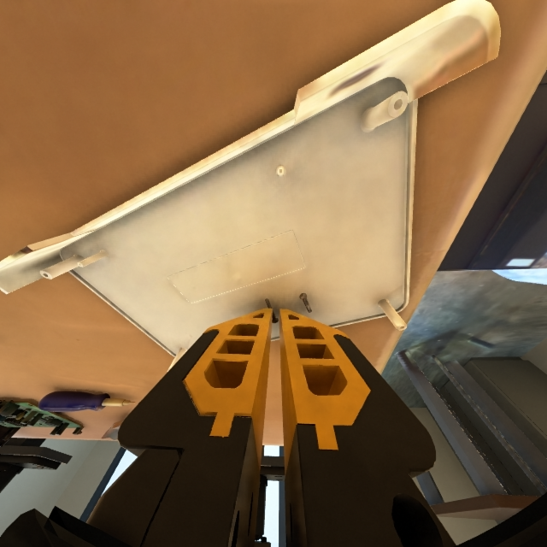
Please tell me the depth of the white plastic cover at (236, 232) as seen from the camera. 0.075 m
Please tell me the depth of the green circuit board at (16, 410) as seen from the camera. 0.209 m
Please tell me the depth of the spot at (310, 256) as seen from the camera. 0.080 m
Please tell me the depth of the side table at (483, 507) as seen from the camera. 0.772 m
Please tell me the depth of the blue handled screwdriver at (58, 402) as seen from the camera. 0.170 m
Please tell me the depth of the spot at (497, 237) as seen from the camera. 0.457 m
